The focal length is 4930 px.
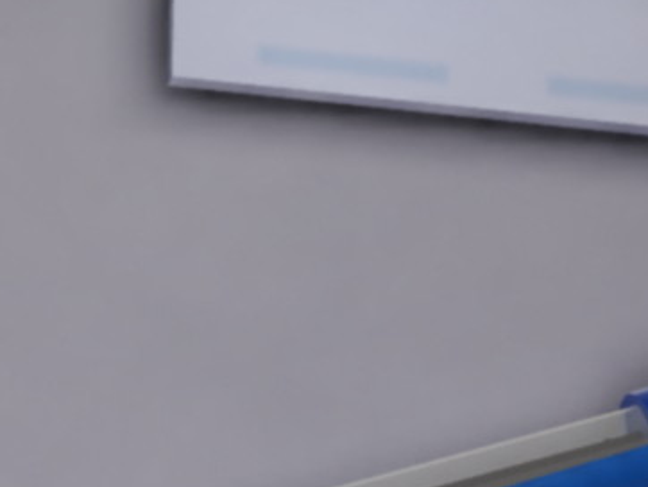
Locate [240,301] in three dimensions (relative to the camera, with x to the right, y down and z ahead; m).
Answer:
(-0.009, 0.006, 0.529)

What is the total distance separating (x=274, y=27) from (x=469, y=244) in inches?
1.25

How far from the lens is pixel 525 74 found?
0.54 m

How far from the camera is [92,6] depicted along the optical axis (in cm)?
53.9

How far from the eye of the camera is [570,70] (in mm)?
543

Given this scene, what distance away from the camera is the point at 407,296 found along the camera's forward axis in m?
0.53

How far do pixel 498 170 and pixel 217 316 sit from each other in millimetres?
37

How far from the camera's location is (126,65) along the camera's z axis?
53.7 cm

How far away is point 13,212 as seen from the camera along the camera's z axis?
527mm

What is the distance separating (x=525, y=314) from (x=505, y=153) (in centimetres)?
1.9

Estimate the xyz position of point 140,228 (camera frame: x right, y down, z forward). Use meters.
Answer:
(-0.020, -0.002, 0.530)

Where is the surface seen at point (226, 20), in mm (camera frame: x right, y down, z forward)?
(-11, -24, 536)

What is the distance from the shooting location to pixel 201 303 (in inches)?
20.79

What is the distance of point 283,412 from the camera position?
0.53 m

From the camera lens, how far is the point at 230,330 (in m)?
0.53
